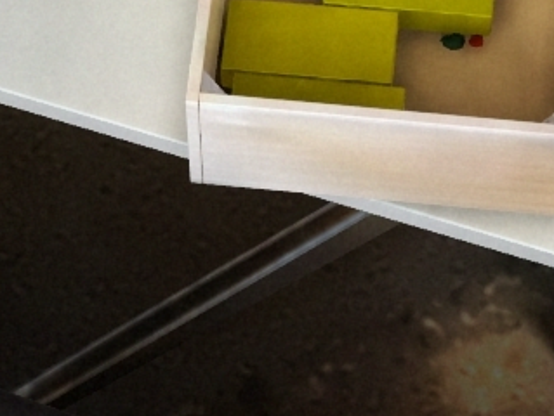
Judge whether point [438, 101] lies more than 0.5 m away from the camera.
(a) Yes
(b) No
(a) Yes
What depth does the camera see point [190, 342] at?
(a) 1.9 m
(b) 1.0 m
(a) 1.9 m
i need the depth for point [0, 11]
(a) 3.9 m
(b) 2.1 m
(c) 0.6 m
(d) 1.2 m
(d) 1.2 m
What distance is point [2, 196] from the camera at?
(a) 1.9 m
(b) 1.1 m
(a) 1.9 m
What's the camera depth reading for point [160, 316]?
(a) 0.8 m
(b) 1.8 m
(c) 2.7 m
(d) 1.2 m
(b) 1.8 m
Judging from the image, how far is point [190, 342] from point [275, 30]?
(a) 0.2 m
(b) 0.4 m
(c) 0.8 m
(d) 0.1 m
(c) 0.8 m
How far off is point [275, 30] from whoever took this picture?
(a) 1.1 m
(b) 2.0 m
(a) 1.1 m
